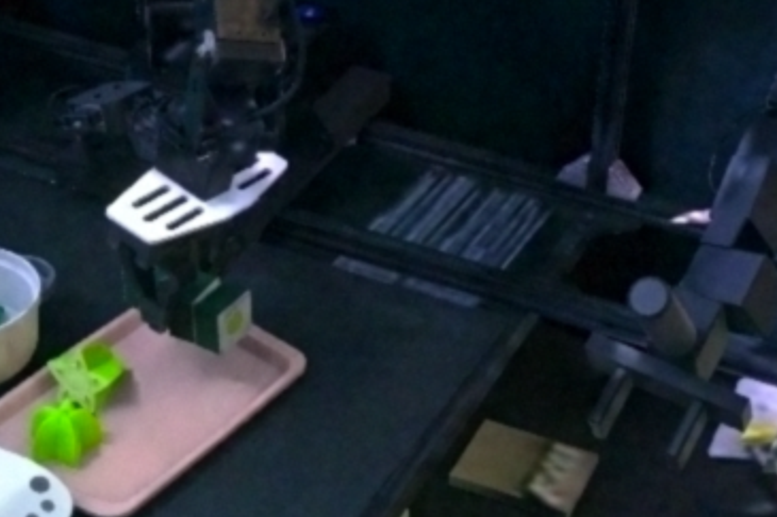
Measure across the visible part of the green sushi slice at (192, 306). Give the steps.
Physical size ~ 4.9 cm
Edge pixels: (179, 338), (206, 274)
Apparent size = sqrt((206 - 179)**2 + (338 - 274)**2) = 69 px
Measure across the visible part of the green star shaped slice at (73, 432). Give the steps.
Physical size ~ 4.7 cm
Edge pixels: (32, 427), (101, 437)
Apparent size = sqrt((101 - 32)**2 + (437 - 427)**2) = 70 px
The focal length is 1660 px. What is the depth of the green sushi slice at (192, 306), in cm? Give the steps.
Depth = focal length * physical size / apparent size = 1660 * 4.9 / 69 = 117.9 cm
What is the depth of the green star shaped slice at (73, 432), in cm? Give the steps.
Depth = focal length * physical size / apparent size = 1660 * 4.7 / 70 = 111.5 cm
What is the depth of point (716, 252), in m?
0.96
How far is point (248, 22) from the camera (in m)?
1.07
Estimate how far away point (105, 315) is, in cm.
128.7
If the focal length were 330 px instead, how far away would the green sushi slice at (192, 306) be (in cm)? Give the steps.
Depth = focal length * physical size / apparent size = 330 * 4.9 / 69 = 23.4 cm
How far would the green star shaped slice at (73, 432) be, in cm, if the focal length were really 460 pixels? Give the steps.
Depth = focal length * physical size / apparent size = 460 * 4.7 / 70 = 30.9 cm
